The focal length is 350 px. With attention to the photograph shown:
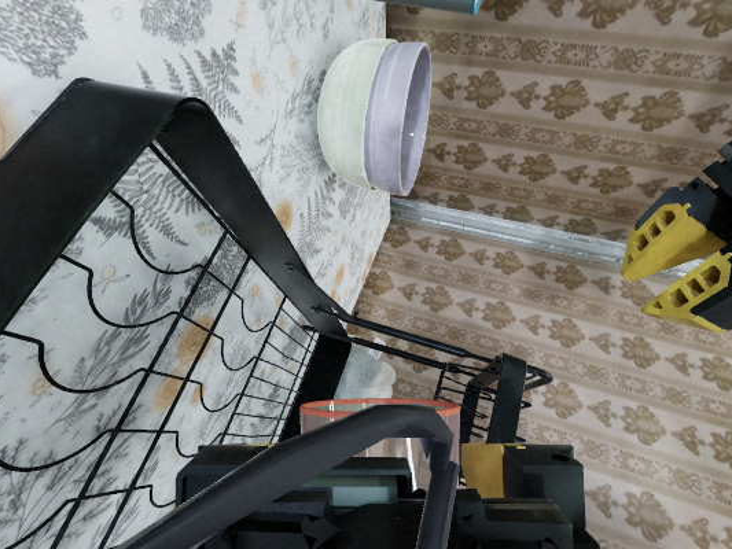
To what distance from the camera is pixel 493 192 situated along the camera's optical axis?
79.4cm

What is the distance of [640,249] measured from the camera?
25.9cm

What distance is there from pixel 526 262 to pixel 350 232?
1.510 ft

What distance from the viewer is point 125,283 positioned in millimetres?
215

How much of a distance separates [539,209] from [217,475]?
83.2cm

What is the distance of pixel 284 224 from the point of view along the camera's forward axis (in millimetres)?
380

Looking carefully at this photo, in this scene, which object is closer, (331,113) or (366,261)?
(331,113)

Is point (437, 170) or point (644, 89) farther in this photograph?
point (437, 170)

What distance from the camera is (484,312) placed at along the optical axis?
764mm

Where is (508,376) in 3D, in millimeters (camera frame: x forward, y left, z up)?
(254, -104, -74)

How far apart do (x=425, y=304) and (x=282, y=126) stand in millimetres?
541

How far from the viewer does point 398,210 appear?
89.6 centimetres

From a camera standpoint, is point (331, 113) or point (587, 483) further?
point (587, 483)

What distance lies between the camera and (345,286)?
64.6cm

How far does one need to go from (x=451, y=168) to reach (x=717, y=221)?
0.59 meters

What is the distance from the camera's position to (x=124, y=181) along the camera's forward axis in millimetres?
198

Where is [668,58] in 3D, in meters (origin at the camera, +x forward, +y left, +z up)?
(0.500, -0.433, 0.309)
